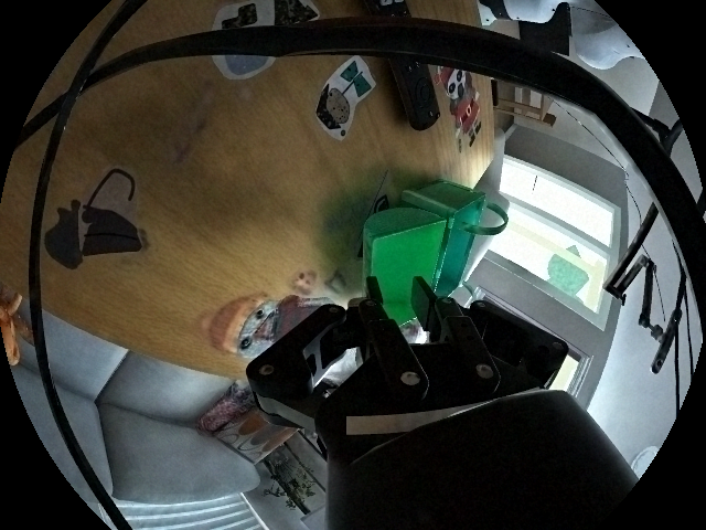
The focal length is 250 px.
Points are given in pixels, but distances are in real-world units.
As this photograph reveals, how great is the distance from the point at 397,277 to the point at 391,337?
0.184 m

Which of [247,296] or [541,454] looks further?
[247,296]

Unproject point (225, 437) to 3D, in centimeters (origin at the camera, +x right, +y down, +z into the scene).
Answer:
(-59.5, 80.7, 84.6)

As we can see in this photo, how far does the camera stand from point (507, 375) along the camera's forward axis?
2.76 inches

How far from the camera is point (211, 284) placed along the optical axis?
0.470 feet

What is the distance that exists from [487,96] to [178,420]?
1475 millimetres

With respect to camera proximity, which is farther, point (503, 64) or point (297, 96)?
point (297, 96)

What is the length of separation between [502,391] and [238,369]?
0.209 metres

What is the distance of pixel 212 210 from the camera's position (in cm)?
12.3

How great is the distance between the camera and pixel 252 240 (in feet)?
0.497

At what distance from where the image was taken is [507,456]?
0.023m

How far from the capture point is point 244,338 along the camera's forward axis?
0.605 feet

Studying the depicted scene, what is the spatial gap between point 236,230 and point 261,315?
7.8cm

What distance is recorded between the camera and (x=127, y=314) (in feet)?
0.344

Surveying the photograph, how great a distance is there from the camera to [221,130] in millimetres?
104

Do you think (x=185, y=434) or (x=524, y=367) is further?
(x=185, y=434)

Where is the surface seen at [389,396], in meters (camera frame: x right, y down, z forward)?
(0.011, 0.040, 0.067)

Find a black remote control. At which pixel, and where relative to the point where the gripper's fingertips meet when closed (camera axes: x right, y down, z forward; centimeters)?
(421, 83), offset (2.7, -16.2, -1.3)
